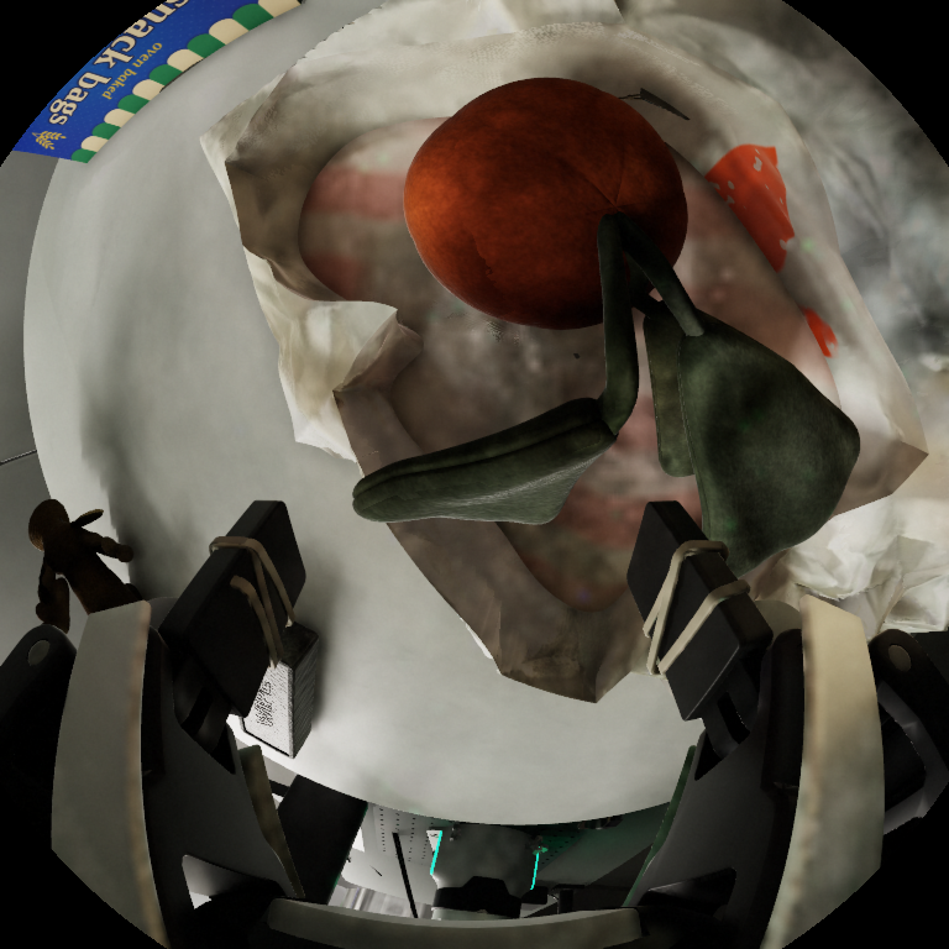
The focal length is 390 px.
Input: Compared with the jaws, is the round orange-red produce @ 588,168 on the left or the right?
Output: right
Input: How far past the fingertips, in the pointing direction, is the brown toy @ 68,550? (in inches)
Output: 2.2
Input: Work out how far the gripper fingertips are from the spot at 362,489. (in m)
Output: 0.026
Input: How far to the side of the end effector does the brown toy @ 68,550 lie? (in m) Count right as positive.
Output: -0.299
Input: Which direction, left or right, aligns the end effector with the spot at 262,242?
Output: left
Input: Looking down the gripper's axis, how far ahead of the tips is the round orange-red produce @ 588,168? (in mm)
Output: 11
